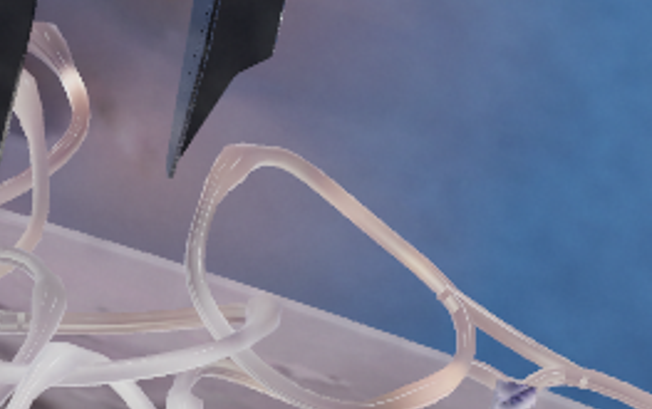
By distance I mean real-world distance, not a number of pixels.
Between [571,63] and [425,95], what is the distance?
0.03 metres

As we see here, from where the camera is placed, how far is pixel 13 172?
1.18 metres

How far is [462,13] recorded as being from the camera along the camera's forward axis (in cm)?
112.7

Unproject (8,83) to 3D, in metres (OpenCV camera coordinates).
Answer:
(-0.054, -0.020, 0.913)

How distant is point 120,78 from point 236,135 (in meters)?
0.03

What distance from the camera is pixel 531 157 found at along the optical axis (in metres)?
1.14

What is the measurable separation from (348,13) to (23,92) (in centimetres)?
9.8

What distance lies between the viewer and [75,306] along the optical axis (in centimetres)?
111.5

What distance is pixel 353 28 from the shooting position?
1.14 meters

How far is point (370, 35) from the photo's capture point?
1.14 meters

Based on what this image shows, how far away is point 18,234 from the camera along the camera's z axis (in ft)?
3.76

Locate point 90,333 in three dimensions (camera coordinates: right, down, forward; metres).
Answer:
(-0.046, 0.025, 1.058)

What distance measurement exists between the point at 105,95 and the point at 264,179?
0.127ft

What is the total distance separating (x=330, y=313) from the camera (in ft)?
3.80

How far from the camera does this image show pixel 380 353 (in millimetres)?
1137

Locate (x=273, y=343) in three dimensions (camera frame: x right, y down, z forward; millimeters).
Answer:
(-11, 29, 1124)
